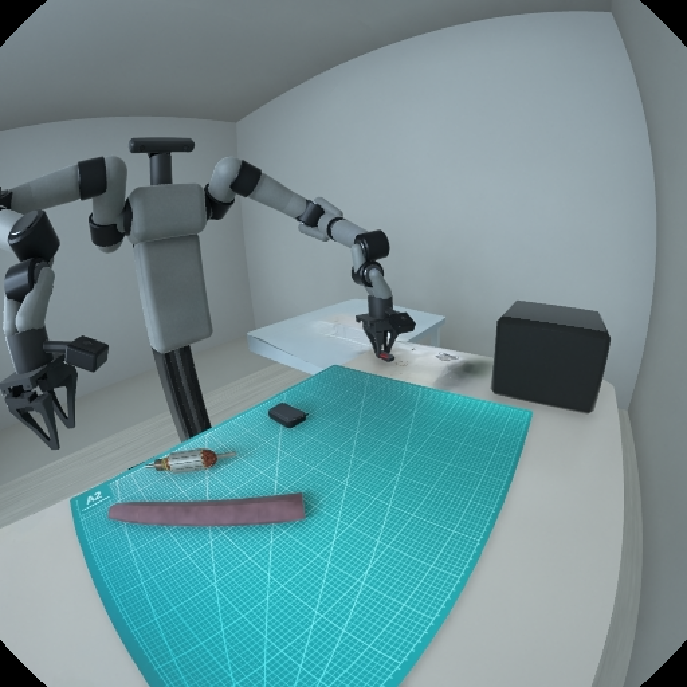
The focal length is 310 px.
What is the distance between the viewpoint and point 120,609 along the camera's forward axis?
16.5 cm

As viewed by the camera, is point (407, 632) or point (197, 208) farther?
point (197, 208)

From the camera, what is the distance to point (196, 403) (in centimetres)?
90.4

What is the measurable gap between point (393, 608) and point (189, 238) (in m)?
0.812

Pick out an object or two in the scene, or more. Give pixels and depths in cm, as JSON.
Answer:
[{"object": "black rounded case", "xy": [297, 417], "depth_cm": 48.5}, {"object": "long maroon bar", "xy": [165, 510], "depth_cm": 28.9}]

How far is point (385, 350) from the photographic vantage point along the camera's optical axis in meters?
0.738

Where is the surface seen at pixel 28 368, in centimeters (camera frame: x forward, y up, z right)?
(22.1, -2.8, -35.0)

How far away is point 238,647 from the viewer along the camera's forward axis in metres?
0.159

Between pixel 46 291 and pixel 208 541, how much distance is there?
339mm

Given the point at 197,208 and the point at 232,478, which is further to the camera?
the point at 197,208

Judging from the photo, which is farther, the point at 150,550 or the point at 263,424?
the point at 263,424

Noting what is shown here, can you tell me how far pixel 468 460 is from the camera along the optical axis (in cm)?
37.3

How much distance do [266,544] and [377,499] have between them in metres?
0.136

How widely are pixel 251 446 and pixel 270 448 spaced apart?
32 millimetres

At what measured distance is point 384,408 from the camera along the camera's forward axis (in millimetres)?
526

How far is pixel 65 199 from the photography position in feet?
1.306

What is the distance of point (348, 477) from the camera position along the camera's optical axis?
372 millimetres

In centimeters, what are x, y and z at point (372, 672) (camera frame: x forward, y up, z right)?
(14.0, -24.7, 2.2)
